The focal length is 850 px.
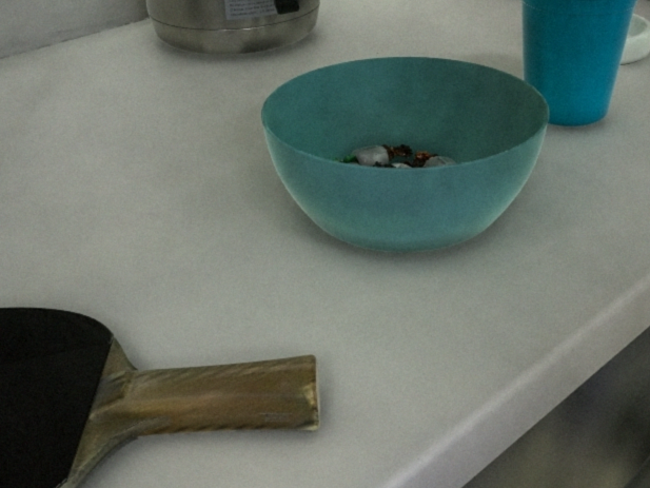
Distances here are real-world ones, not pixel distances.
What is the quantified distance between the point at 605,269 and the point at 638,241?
0.127 feet

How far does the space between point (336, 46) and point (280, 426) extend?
1.665ft

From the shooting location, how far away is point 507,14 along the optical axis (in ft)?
2.853

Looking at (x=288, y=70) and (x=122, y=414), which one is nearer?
(x=122, y=414)

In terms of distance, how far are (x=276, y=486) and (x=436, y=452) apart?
0.229 feet

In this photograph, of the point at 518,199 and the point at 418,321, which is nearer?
the point at 418,321

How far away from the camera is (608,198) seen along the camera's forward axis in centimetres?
54.0

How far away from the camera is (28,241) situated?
522 mm

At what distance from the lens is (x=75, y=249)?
0.513 m

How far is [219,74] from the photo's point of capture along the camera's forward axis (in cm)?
75.2

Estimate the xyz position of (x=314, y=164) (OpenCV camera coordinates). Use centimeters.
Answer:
(-0.6, -4.2, 45.5)

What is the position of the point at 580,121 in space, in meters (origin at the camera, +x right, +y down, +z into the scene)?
(0.189, -0.090, 0.626)

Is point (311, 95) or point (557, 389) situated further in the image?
point (311, 95)

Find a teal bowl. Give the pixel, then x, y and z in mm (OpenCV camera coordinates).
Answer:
(510,113), at (120, -84, 547)

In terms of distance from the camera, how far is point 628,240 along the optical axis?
497 mm

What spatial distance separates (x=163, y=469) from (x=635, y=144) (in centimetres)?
41.3

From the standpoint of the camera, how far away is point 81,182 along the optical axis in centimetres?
58.6

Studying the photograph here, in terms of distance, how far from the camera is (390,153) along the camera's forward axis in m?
0.571
